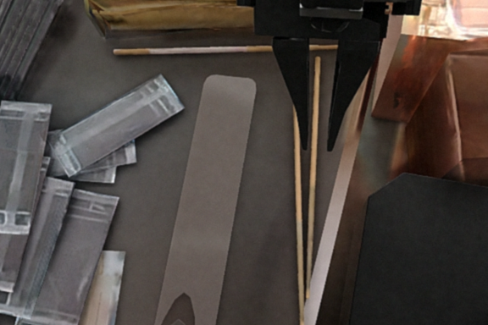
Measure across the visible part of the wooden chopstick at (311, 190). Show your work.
True size ≈ 23.8 cm
Edges: (307, 298), (318, 56)
Size in the image = √((318 − 307)² + (298 − 56)²) = 242 px
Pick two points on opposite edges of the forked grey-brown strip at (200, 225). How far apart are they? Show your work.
True size ≈ 5.3 cm
Edges: (175, 220), (231, 231)
Size in the image = √((231 − 175)² + (231 − 220)²) = 57 px
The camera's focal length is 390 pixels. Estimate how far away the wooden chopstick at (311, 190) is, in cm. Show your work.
Distance = focal length × true size ÷ size in the image = 390 × 23.8 ÷ 242 = 38.4 cm
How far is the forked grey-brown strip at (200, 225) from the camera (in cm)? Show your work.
Distance = focal length × true size ÷ size in the image = 390 × 5.3 ÷ 57 = 36.3 cm
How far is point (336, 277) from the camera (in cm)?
98.0
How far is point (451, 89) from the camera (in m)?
0.74
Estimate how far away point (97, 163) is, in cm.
36.7
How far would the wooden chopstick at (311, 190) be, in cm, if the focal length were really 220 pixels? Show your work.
Distance = focal length × true size ÷ size in the image = 220 × 23.8 ÷ 242 = 21.6 cm
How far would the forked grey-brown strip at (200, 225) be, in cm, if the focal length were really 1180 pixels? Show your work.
Distance = focal length × true size ÷ size in the image = 1180 × 5.3 ÷ 57 = 109.7 cm
